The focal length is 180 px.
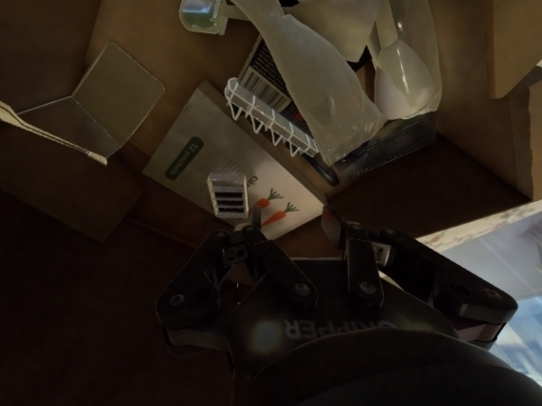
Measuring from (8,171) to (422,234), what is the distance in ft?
1.020

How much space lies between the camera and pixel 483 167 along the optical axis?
0.160m

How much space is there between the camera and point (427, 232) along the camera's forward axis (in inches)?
6.43

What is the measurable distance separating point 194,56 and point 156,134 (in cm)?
8.8

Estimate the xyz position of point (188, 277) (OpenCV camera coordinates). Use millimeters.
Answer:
(-38, 33, 81)

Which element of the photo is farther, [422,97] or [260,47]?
[422,97]

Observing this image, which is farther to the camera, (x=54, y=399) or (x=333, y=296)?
(x=54, y=399)

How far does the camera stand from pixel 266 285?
0.271ft

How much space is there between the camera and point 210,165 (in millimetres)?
183

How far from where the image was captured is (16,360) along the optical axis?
104 millimetres

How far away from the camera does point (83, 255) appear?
16.6cm

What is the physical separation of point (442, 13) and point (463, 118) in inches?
2.94

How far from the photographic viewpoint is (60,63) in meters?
0.124

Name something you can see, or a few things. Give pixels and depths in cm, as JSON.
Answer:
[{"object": "folded beige panels", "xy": [73, 124], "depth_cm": 15.1}, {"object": "translucent plastic bag", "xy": [320, 81], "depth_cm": 10.2}]

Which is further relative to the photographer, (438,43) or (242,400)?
(438,43)

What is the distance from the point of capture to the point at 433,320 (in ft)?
0.236

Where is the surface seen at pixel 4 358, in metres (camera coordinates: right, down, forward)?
(-0.161, 0.093, 0.102)

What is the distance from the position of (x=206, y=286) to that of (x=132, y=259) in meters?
0.177
